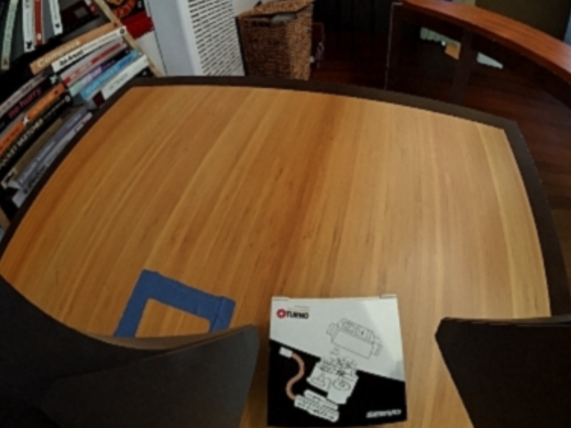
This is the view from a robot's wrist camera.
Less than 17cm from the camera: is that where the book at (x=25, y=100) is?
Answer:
No.
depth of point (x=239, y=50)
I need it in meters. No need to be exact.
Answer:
Approximately 1.25m.
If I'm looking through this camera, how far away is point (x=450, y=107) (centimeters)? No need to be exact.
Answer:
Approximately 26cm.
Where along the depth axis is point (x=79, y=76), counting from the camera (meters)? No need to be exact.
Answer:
Approximately 0.44m.
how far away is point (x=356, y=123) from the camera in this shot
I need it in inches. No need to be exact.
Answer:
Approximately 10in.
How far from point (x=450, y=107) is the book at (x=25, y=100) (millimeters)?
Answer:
Approximately 700mm.
